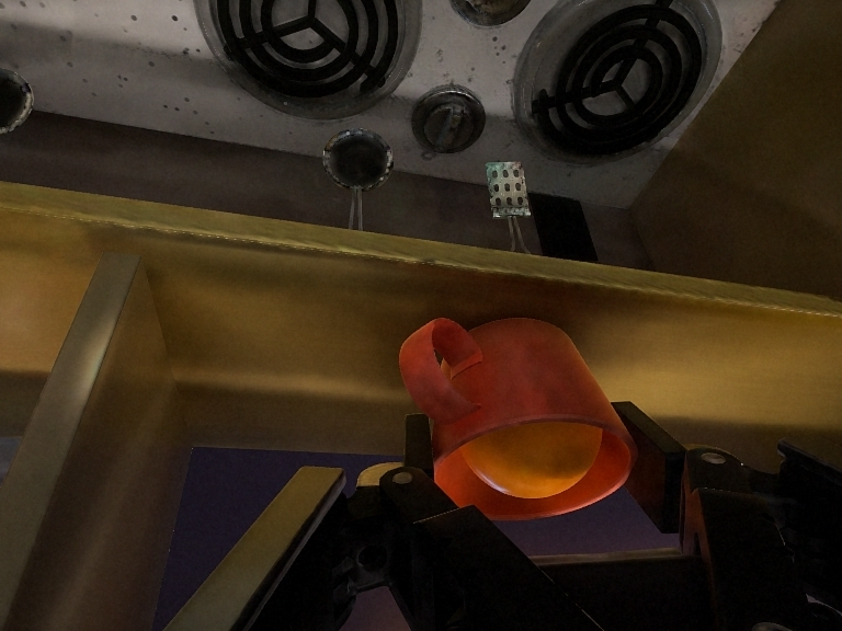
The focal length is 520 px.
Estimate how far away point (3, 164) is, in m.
0.326
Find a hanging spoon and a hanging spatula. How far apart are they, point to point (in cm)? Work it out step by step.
Hanging spoon: at (361, 148), depth ~ 31.8 cm
Hanging spatula: at (501, 214), depth ~ 32.3 cm
Difference across the image ~ 9.5 cm
Depth difference = 32.3 - 31.8 = 0.5 cm
Straight-line distance = sqrt(difference across the image**2 + depth difference**2) = sqrt(9.5**2 + 0.5**2) = 9.5 cm
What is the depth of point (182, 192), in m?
0.347
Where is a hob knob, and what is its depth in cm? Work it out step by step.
Location: (454, 123)
Opposite edges: (425, 135), (471, 114)
Apparent span = sqrt((471 - 425)**2 + (135 - 114)**2) = 51 px
Actual span ~ 3.5 cm
Depth = focal length * actual span / apparent span = 520 * 3.5 / 51 = 35.7 cm
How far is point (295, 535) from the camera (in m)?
0.091
